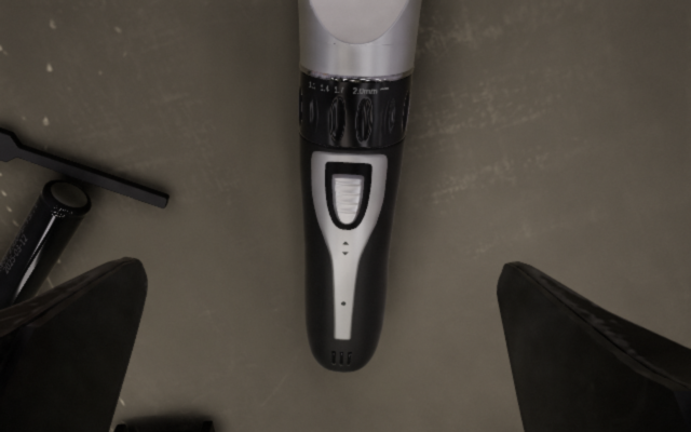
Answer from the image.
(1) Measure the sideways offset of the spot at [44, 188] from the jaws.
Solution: 0.107 m left.
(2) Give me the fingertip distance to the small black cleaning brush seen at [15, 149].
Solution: 0.153 m.
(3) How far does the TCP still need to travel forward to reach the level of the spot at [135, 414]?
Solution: 0.030 m.
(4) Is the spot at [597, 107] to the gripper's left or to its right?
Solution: Right.
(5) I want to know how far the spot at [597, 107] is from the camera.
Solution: 0.221 m.
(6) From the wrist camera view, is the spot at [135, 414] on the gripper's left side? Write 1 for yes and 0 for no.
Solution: 1
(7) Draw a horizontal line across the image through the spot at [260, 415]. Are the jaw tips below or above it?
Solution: Above.
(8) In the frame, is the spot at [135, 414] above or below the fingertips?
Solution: Below.
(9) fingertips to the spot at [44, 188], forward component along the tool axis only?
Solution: 0.068 m.
